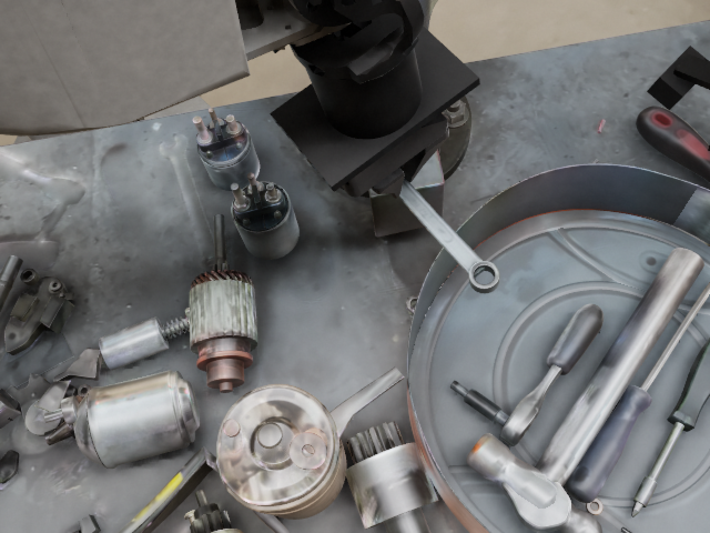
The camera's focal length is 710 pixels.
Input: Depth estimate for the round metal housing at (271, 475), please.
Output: 43.9 cm.
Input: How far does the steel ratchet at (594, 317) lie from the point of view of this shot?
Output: 56.0 cm.
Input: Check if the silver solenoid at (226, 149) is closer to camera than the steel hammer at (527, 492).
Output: No.
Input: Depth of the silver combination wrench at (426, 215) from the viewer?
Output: 47.7 cm.
